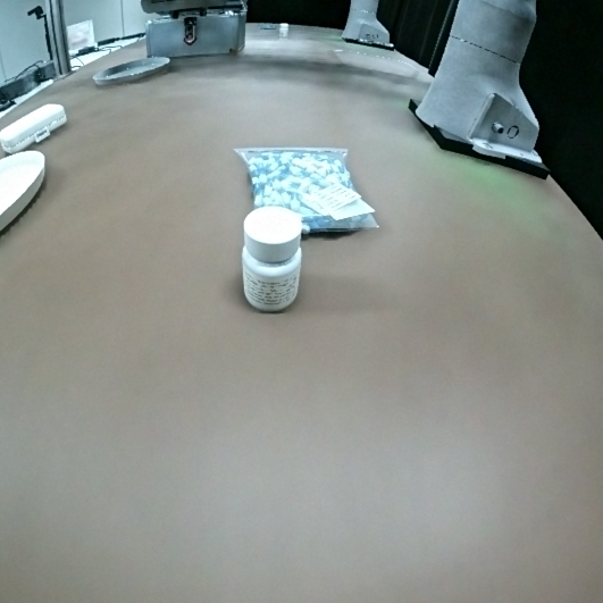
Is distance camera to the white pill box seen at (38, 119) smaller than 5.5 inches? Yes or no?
No
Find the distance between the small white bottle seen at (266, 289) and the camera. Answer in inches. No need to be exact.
7
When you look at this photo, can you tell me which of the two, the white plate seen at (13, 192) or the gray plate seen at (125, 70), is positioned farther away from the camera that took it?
gray plate
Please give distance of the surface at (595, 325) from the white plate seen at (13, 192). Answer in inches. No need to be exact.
25
